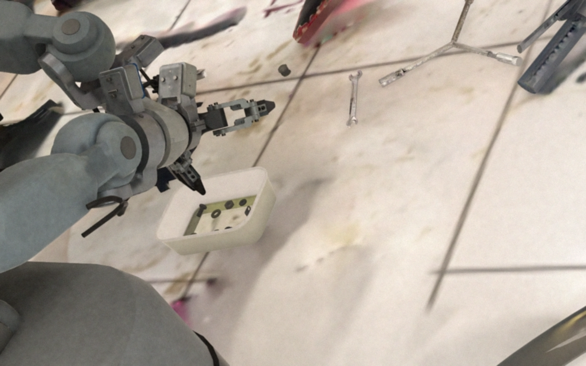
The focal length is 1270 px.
Operator: What distance is there between the silver wrench near column 353, row 103 and the spot at column 387, row 78? [metres] Digits only.
Robot: 0.07
Operator: how far away is the silver wrench near column 353, row 103 from the camera in this shot
[metres] Digits only.
Robot: 1.99
Operator: Depth of the spot at column 545, row 354 from the viewer? [metres] Digits only.
Robot: 1.35
Operator: Give the depth of the spot at column 387, row 78 relative to the camera. [metres] Digits only.
Robot: 1.98
